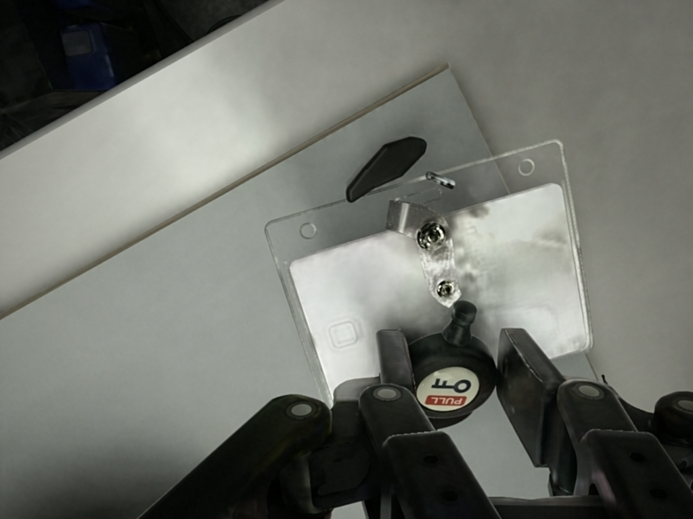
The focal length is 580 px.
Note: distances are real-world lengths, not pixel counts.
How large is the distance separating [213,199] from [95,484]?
13.2 cm

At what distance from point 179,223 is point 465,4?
12.5 centimetres

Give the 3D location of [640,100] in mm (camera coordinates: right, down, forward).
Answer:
(103, -56, 203)

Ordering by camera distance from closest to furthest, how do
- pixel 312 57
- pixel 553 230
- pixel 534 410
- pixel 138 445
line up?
pixel 534 410
pixel 553 230
pixel 312 57
pixel 138 445

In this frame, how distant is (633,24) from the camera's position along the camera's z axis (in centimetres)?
19.6

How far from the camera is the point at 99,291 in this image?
8.46 inches

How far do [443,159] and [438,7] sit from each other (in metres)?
0.050

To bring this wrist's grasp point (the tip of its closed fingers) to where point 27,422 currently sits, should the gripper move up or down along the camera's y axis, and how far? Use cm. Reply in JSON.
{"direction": "down", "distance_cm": 3.6}

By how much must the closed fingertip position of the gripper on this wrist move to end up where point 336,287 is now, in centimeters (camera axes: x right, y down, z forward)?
(-3.2, -2.1, 0.1)

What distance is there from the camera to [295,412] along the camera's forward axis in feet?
0.381

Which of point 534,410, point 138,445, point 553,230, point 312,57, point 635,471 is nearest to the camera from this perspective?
point 635,471

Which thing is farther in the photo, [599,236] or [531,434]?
[599,236]

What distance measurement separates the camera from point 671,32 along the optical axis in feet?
0.646

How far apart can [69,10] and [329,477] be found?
2.535ft

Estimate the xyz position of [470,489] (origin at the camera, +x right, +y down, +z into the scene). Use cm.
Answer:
(1.9, 3.4, 8.6)

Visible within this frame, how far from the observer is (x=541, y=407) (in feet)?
0.438

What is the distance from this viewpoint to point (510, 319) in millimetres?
180

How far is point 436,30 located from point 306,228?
82mm

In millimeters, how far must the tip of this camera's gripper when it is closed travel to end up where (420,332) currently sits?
12

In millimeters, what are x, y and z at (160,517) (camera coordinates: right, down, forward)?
(-28, 39, 87)

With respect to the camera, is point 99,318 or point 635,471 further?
point 99,318

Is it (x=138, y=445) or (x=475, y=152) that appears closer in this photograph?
(x=475, y=152)

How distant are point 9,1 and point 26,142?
35.8 cm

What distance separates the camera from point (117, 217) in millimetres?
215

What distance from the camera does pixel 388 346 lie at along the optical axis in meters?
0.154

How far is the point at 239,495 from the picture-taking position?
0.092 metres

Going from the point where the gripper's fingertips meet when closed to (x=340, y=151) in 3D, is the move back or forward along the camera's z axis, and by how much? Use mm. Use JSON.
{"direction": "forward", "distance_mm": 31}
